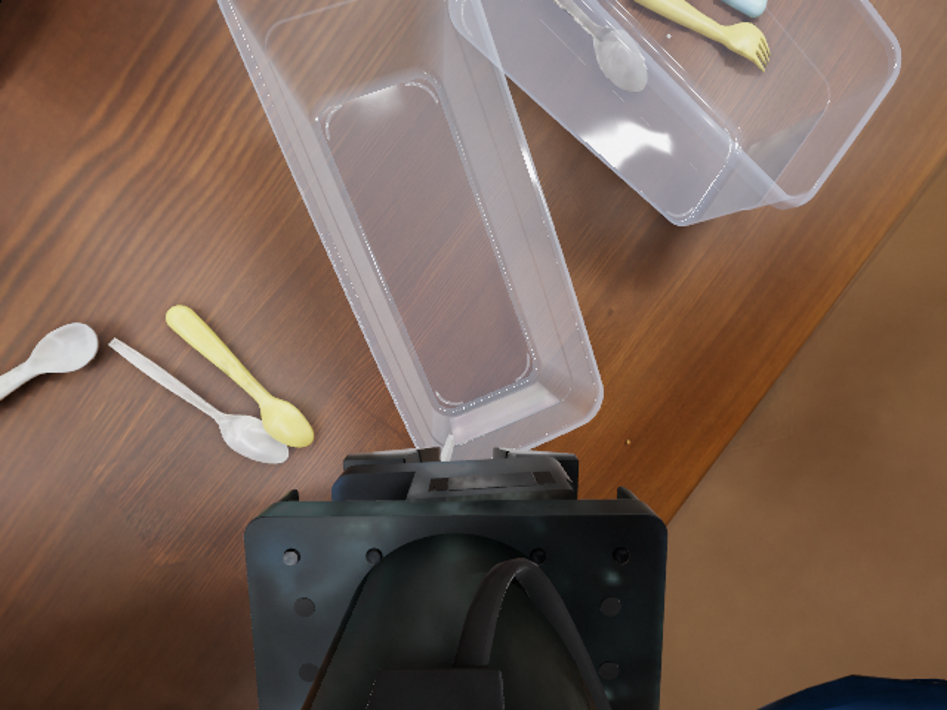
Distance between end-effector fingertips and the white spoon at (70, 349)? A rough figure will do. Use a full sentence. The white spoon at (70, 349) lies roughly 0.34 metres from the fingertips.
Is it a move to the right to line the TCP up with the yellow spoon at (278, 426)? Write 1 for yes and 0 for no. 0
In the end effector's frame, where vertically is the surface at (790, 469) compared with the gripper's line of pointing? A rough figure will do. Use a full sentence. The vertical component of the surface at (790, 469)'s offset from the gripper axis, in the wrist image, is 0.06 metres down.
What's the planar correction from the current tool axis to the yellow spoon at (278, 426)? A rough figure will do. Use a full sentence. Aligning the claw with the yellow spoon at (278, 426) in the gripper's own frame takes 0.17 metres left and 0.01 metres down.
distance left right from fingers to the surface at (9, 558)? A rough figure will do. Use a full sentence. Compared with the fingertips, the surface at (9, 558) sits off to the side by 0.40 metres left.
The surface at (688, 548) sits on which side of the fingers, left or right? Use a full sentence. To grasp the surface at (688, 548), the jaws have to slide right.
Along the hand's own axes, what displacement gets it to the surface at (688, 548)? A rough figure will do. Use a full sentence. Measured from the fingertips in gripper coordinates, the surface at (688, 548) lies 0.23 metres right, 0.16 metres down and 0.13 metres forward.
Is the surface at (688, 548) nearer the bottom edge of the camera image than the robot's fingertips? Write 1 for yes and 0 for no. 1.
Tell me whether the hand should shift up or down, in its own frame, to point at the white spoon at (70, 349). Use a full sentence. In the gripper's frame, the vertical direction toward the white spoon at (70, 349) is up.
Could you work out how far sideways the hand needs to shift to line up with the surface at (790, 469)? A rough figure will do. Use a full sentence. The TCP must translate sideways to align with the surface at (790, 469), by 0.30 metres right.
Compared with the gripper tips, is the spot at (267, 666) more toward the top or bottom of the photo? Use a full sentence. The spot at (267, 666) is nearer the bottom of the photo than the gripper tips.
